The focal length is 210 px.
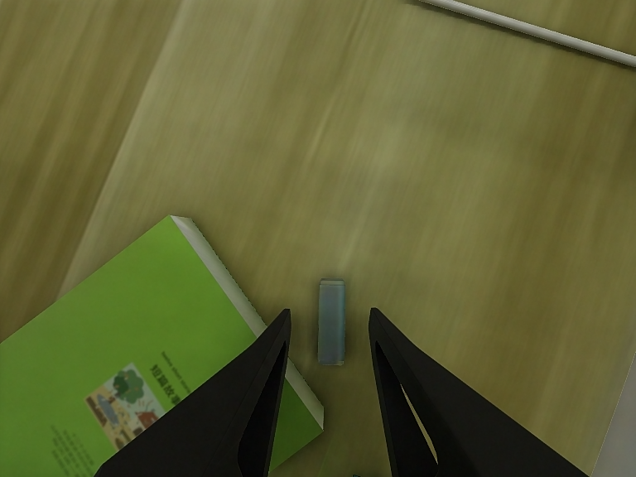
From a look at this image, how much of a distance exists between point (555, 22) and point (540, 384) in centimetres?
23.3

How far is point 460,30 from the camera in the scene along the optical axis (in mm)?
140

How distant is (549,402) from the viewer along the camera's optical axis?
0.425 feet

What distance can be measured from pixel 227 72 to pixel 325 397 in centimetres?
22.5

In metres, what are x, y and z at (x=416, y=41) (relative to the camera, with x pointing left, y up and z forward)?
(-0.066, 0.132, 0.141)

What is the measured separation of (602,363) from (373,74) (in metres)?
0.232

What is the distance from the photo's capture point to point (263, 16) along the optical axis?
14.5 centimetres

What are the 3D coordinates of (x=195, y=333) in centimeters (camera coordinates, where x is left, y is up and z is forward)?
(7.0, -5.4, 12.0)

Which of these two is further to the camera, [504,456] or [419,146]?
[419,146]

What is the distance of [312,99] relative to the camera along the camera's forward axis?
0.464 feet

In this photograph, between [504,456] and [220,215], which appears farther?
[220,215]

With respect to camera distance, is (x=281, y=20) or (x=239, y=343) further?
(x=281, y=20)

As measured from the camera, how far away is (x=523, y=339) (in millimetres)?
131

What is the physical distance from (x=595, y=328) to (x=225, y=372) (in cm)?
21.1

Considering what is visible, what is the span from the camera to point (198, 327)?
0.120m

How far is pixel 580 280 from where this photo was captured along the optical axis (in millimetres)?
131

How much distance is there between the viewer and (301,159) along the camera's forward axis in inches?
5.52
